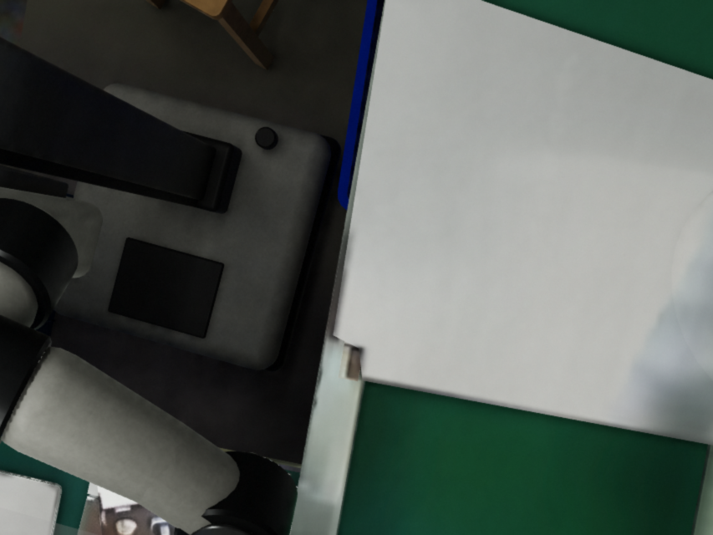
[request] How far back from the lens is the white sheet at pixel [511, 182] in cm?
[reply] ~107.2 cm
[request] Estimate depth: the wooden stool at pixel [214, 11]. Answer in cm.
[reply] ~142.2 cm
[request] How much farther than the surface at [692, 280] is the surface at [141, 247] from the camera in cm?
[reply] ~65.4 cm
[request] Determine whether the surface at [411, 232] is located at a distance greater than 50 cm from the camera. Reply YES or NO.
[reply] YES
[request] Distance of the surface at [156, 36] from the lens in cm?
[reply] ~191.5 cm
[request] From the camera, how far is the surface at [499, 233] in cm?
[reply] ~107.3 cm
